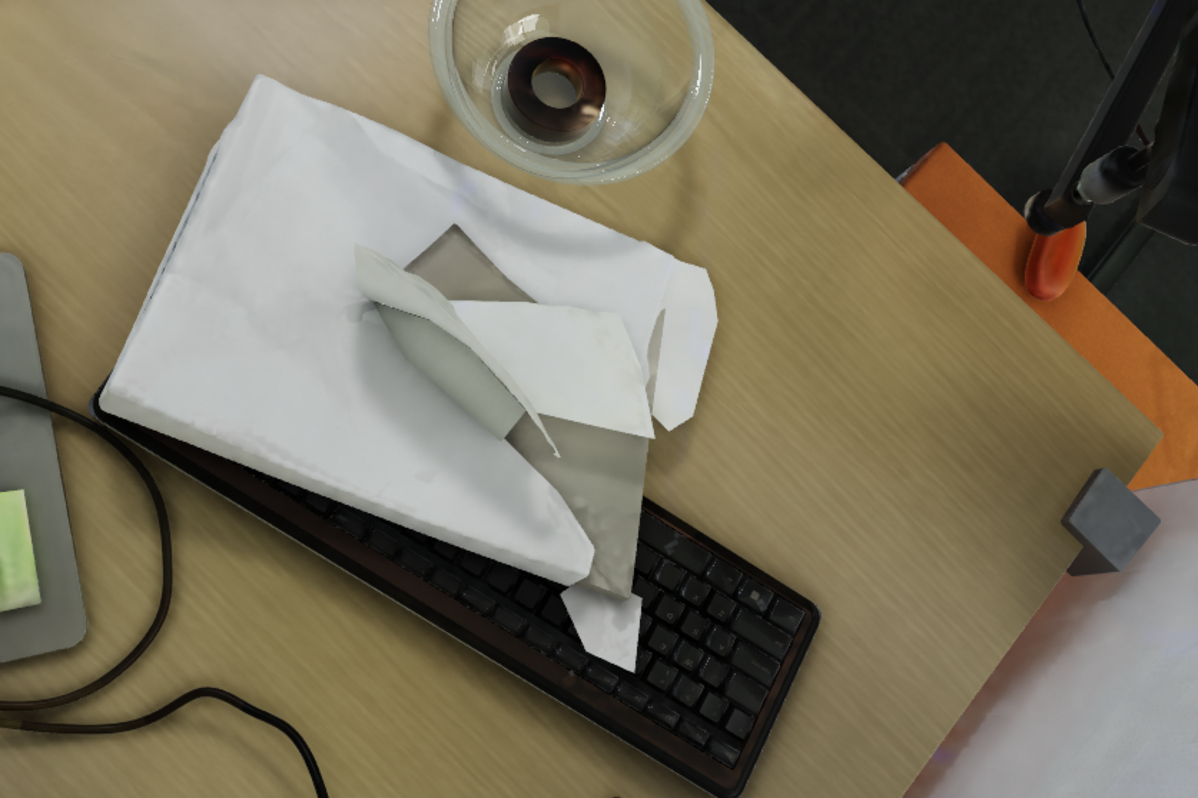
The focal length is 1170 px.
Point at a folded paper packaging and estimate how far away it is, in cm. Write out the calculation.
Pixel: (425, 303)
Edge pixels: (169, 246), (646, 460)
Size in the image = √((646 - 169)² + (460 - 246)²) = 523 px
Physical size ≈ 30.6 cm
Distance = focal length · physical size / size in the image = 1170 · 30.6 / 523 = 68.5 cm
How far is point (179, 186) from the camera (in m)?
0.729
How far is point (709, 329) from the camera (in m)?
0.753
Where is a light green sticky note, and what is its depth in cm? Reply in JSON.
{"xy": [12, 562], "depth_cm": 66.2}
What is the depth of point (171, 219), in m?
0.725
